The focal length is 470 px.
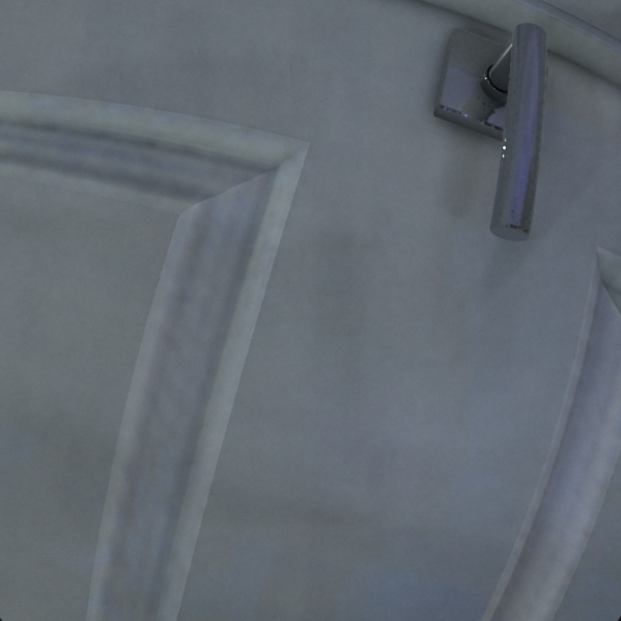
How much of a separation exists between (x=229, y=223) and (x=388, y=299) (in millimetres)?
92

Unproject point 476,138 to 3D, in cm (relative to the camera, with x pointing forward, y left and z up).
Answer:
(24.6, -9.4, 9.8)

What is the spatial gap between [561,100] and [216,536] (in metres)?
0.330

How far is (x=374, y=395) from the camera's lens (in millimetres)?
235

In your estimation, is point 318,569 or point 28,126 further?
point 28,126

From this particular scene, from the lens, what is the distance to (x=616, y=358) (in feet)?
0.810

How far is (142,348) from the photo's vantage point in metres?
0.234

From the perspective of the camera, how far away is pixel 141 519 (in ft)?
0.765

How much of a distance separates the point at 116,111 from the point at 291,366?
178 mm

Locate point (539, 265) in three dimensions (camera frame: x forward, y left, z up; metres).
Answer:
(0.242, -0.128, 0.026)

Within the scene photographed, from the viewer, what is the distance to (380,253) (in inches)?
9.44

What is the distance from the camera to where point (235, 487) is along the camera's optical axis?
0.755 ft

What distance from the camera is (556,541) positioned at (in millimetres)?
239

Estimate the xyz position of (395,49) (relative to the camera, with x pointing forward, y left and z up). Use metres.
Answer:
(0.248, -0.051, 0.155)

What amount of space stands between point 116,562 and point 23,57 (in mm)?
325

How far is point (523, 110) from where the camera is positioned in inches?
7.06

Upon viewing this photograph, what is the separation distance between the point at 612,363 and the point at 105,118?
1.107ft

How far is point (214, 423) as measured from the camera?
0.774 feet

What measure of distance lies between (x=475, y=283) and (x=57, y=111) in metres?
0.266
